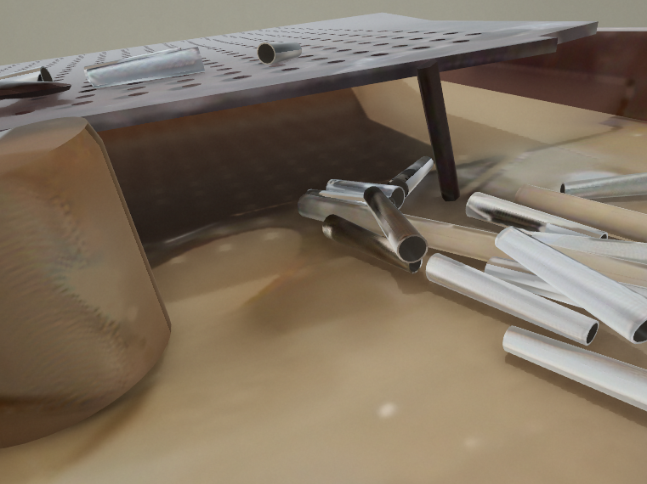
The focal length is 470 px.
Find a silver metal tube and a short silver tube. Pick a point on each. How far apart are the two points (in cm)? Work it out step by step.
Silver metal tube: at (556, 320), depth ≈ 9.5 cm
Short silver tube: at (279, 49), depth ≈ 16.5 cm
Difference in the image plane ≈ 11.2 cm
Depth difference = 16.5 - 9.5 = 7.0 cm
Straight-line distance = sqrt(difference in the image plane^2 + depth difference^2) = sqrt(11.2^2 + 7.0^2) = 13.2 cm
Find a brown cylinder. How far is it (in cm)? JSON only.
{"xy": [1, 353], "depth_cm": 8.2}
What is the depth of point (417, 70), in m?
0.134
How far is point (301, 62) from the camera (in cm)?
16.1
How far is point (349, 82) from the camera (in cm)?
13.0
